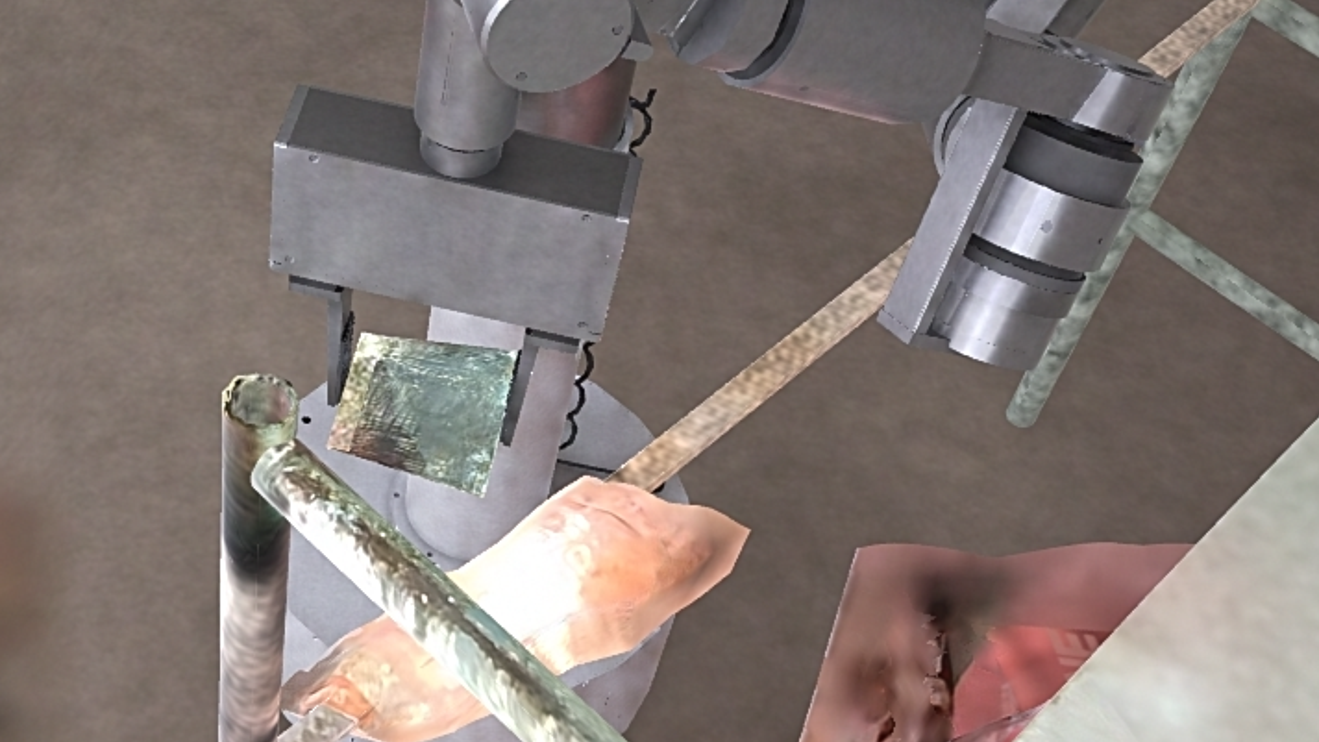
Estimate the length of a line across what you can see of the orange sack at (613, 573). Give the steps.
Real size ≈ 14.1 cm
Endpoints: (555, 494), (654, 629)
Size in the image = sqrt((654 - 555)^2 + (629 - 494)^2) = 167 px
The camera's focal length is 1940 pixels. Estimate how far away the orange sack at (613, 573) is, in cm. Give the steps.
Distance = focal length * real size / size in the image = 1940 * 14.1 / 167 = 163.8 cm
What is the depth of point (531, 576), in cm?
155.3
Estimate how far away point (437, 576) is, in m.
1.067
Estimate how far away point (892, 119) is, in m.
0.838
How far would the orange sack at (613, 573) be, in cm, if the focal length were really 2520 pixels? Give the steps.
Distance = focal length * real size / size in the image = 2520 * 14.1 / 167 = 212.8 cm
